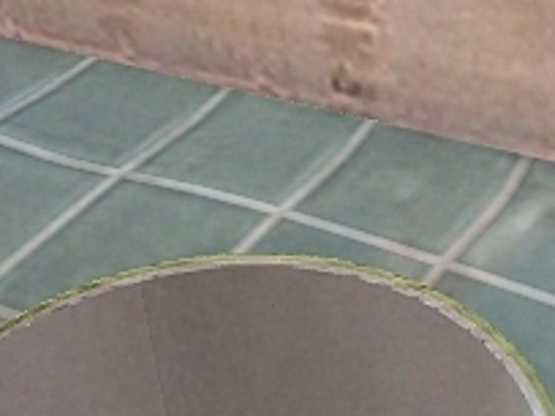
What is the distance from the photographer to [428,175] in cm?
28.5

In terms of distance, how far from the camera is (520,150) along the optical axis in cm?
30.3

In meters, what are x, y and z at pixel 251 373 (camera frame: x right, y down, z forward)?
(-0.004, 0.024, 0.199)

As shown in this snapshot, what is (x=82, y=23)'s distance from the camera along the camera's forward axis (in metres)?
0.349

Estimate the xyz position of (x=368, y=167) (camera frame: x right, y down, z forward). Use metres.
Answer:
(0.020, -0.009, 0.289)

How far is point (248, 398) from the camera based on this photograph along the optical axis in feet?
0.662

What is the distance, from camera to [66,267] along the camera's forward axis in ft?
0.886

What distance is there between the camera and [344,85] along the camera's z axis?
1.044ft

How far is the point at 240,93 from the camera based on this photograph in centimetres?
31.9

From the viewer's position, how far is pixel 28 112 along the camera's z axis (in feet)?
1.034

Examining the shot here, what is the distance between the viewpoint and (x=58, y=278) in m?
0.268
